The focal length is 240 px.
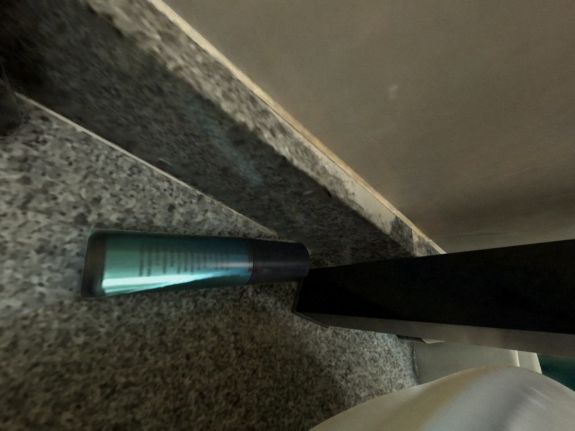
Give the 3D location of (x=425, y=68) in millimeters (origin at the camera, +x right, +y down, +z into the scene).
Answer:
(46, -49, 79)

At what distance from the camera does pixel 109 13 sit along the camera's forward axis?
0.070 meters

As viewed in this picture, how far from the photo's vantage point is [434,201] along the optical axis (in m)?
0.136

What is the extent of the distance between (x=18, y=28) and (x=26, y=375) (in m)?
0.119

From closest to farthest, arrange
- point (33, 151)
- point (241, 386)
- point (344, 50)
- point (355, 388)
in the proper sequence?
point (344, 50), point (33, 151), point (241, 386), point (355, 388)

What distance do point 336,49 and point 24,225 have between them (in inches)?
5.37

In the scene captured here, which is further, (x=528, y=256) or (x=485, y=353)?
(x=485, y=353)

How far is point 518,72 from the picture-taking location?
7.4 cm

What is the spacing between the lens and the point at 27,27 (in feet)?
0.248

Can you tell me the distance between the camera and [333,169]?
122 millimetres

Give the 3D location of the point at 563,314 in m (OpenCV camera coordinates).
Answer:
(0.085, 0.030, 0.073)

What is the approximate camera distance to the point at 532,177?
107mm

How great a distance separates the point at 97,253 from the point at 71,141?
0.208 feet

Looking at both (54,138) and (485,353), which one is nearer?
(54,138)

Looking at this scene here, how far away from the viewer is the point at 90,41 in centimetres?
7.5

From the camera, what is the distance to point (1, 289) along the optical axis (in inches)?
3.47

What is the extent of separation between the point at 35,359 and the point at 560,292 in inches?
7.24
